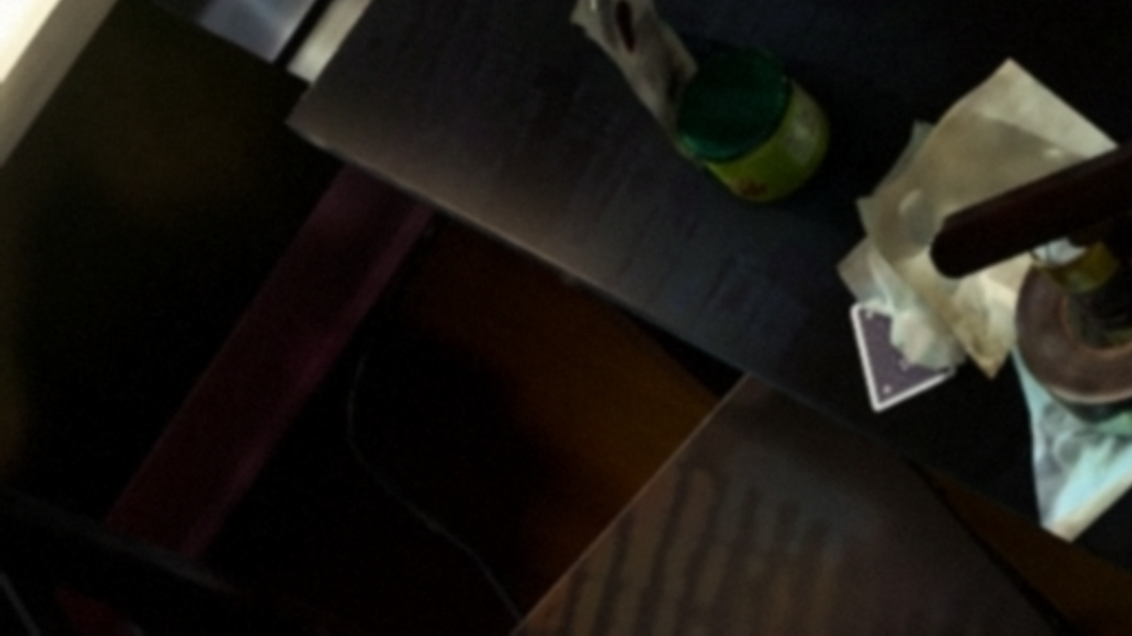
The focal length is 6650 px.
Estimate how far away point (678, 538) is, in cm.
482.0
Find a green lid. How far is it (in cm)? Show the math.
Position in the image: (727, 106)
Endpoints: (686, 151), (778, 59)
Size in the image = √((778 - 686)² + (151 - 59)²) = 130 px
Real size ≈ 8.8 cm
Depth = focal length × real size / size in the image = 6650 × 8.8 / 130 = 450.2 cm
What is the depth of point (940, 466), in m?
4.370
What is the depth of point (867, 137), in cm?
454.5
